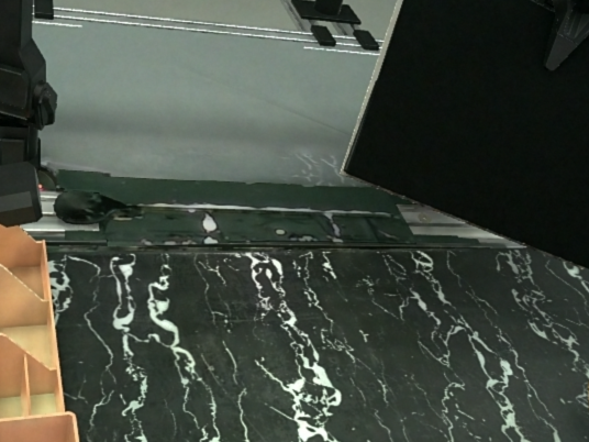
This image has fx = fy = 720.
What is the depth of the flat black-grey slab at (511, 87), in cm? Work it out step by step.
Actual span ≈ 23.6 cm
Endpoints: (460, 220), (544, 6)
Apparent span = √((544 − 460)² + (220 − 6)²) = 230 px
Distance = focal length × actual span / apparent span = 720 × 23.6 / 230 = 73.9 cm
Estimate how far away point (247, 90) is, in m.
1.15
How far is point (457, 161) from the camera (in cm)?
71.0
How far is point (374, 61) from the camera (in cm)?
133.1
